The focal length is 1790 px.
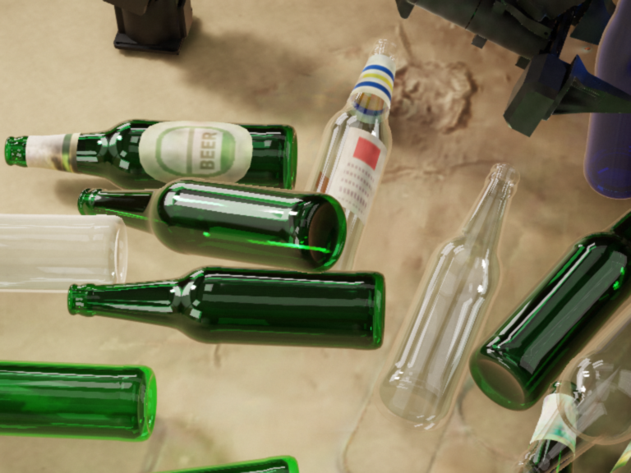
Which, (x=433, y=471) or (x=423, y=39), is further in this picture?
(x=423, y=39)

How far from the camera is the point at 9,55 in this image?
68.19 inches

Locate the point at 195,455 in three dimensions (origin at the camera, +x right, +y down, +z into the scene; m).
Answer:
(-0.096, 0.175, 1.423)

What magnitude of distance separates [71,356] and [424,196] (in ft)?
1.132

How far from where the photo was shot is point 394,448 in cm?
142.0

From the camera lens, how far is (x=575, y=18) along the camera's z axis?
1.516m

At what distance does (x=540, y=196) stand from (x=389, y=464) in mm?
313

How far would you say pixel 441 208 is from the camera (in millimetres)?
1582

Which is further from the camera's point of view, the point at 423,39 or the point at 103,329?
the point at 423,39

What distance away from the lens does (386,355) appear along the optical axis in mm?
1479

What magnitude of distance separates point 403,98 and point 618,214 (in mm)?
239

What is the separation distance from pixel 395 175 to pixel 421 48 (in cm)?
16.6

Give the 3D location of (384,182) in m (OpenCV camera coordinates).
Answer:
(0.062, -0.048, 1.605)

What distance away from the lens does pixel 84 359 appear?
4.886 feet

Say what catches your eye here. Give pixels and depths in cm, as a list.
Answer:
- clear bottle [462,278]: 144.9 cm
- green bottle [317,220]: 142.7 cm

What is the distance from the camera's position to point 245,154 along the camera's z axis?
1552mm

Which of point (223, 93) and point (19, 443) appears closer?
point (19, 443)

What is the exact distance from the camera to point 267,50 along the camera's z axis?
5.652ft
